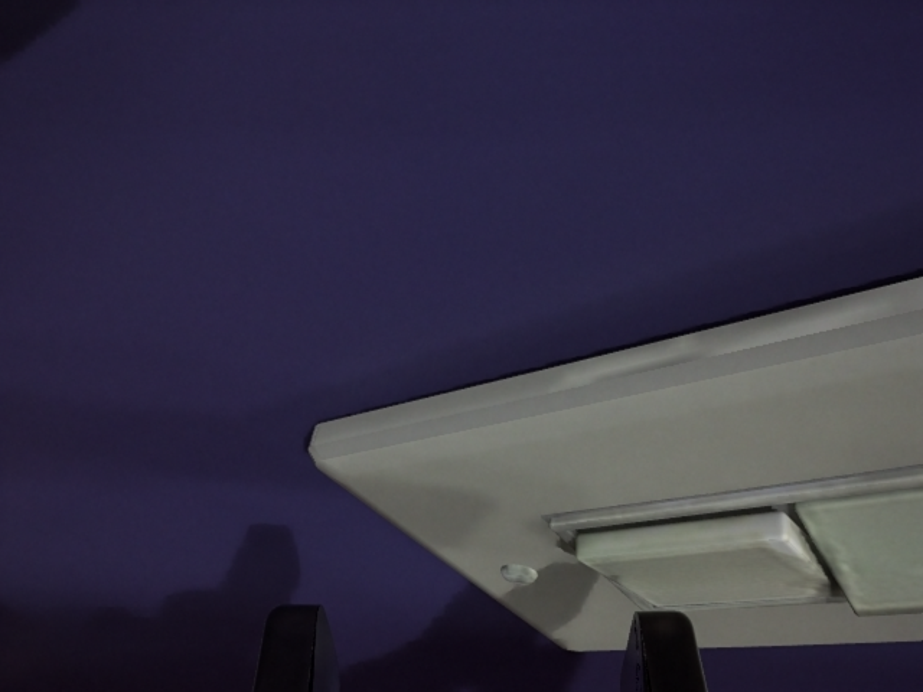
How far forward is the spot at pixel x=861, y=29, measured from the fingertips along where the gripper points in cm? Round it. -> 1 centimetre
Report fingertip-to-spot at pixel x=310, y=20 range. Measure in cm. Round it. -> 8 centimetres
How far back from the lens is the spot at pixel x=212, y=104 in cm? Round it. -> 9 centimetres
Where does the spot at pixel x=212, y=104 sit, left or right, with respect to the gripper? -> left
